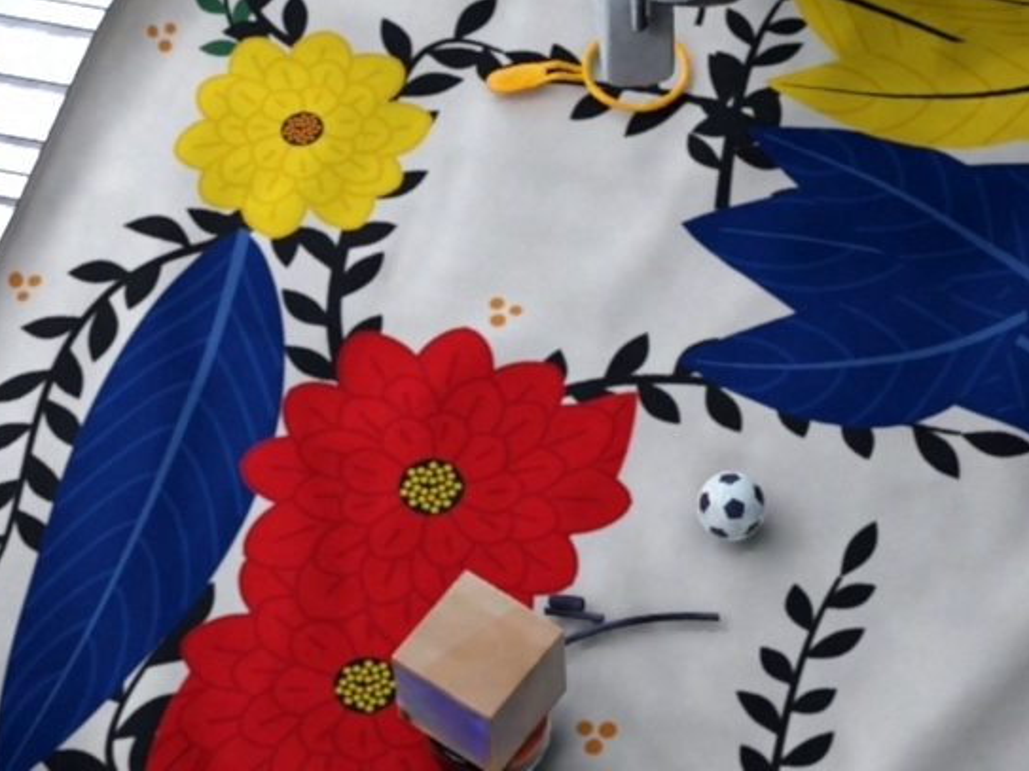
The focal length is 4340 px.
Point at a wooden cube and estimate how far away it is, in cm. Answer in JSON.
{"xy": [484, 701], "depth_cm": 205.3}
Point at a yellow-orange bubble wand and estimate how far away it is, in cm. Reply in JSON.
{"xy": [497, 78], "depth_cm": 238.2}
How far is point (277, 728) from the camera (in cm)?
214.3
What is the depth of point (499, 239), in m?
2.325
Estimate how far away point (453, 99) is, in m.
2.384
